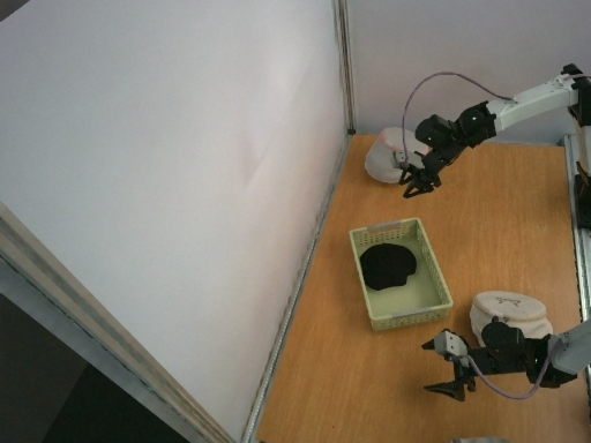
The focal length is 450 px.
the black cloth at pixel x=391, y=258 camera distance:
1.26 m
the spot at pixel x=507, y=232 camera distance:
1.29 m
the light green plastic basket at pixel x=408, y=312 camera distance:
1.10 m
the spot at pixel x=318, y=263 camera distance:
1.33 m
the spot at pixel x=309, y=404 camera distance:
1.07 m
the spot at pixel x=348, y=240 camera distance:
1.37 m
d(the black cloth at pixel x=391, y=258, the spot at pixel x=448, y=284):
0.16 m
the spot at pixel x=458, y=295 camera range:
1.19 m
